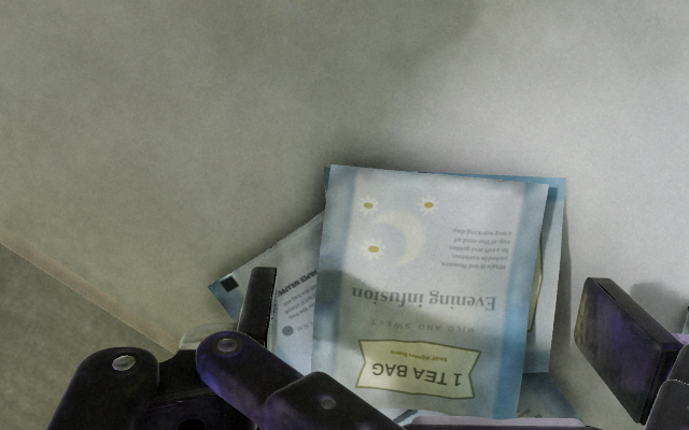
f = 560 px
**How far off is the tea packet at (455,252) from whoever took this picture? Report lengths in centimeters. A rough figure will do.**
~17 cm

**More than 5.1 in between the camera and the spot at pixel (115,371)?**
nope

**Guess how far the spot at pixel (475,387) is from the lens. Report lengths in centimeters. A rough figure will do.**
~18 cm

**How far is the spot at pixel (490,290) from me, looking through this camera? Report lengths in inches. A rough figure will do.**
~7 in

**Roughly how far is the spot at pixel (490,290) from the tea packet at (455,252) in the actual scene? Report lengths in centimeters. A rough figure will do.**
~2 cm

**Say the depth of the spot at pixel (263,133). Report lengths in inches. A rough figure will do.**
~7 in

